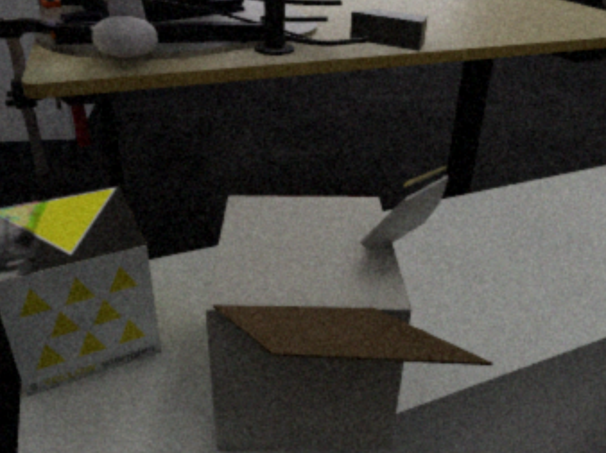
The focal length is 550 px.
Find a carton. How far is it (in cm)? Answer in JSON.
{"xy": [277, 294], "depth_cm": 36.5}
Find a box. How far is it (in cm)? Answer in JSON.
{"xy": [86, 242], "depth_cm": 44.8}
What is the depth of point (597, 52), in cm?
105.2
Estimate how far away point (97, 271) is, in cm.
43.6
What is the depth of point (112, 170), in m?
1.208
